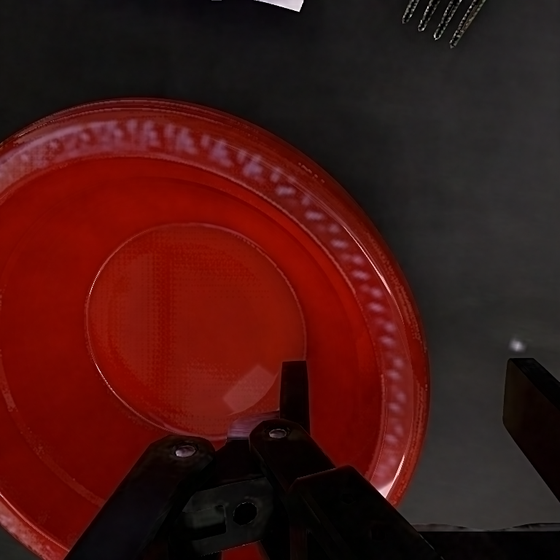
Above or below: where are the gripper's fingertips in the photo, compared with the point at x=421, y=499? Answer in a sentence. In the photo, the gripper's fingertips are above the point at x=421, y=499.
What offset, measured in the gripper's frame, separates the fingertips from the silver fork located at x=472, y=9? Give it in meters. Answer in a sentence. The silver fork located at x=472, y=9 is 0.023 m to the right, 0.108 m up and 0.038 m forward.
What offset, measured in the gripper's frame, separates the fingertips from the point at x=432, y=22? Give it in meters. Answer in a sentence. The point at x=432, y=22 is 0.015 m to the right, 0.107 m up and 0.056 m forward.
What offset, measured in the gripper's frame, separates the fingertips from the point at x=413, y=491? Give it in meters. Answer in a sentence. The point at x=413, y=491 is 0.020 m to the right, 0.078 m down and 0.055 m forward.
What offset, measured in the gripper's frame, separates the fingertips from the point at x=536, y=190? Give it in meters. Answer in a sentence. The point at x=536, y=190 is 0.054 m to the right, 0.051 m up and 0.050 m forward.
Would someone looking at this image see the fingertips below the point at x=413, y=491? No.
